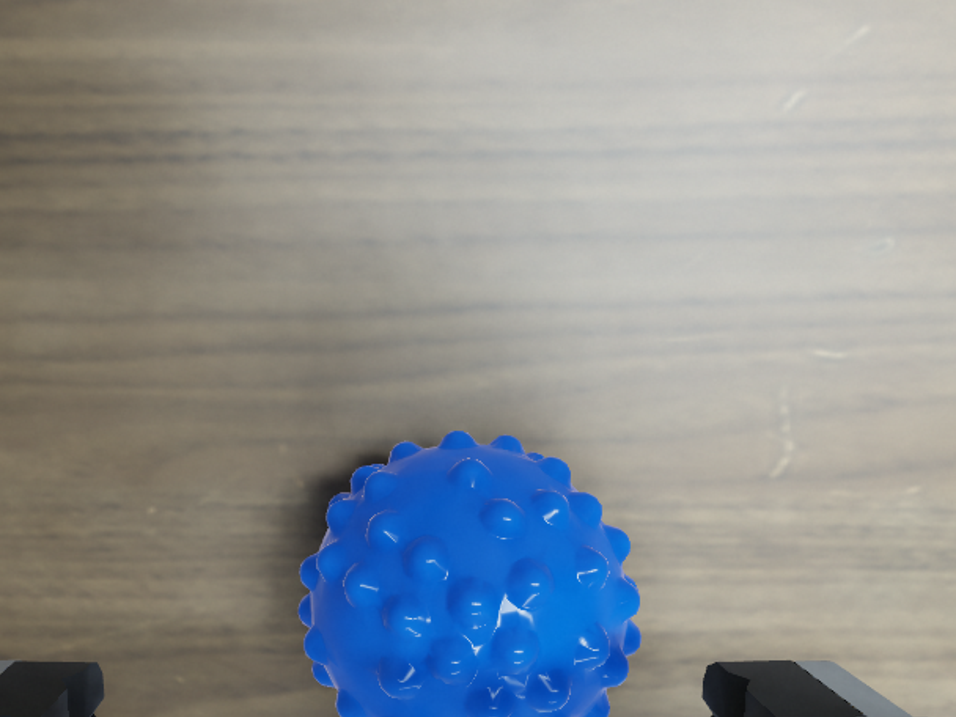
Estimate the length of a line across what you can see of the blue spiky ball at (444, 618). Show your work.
Physical size ≈ 5.3 cm
Opposite edges: (335, 687), (601, 520)
Size in pixels = √((601 − 335)² + (687 − 520)²) = 314 px
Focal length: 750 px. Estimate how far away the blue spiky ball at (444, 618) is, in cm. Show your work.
Depth = focal length × physical size / size in pixels = 750 × 5.3 / 314 = 12.7 cm
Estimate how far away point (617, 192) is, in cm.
15.8
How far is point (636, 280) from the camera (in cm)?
16.0
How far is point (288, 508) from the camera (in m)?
0.166
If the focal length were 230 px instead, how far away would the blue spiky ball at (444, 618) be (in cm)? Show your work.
Depth = focal length × physical size / size in pixels = 230 × 5.3 / 314 = 3.9 cm
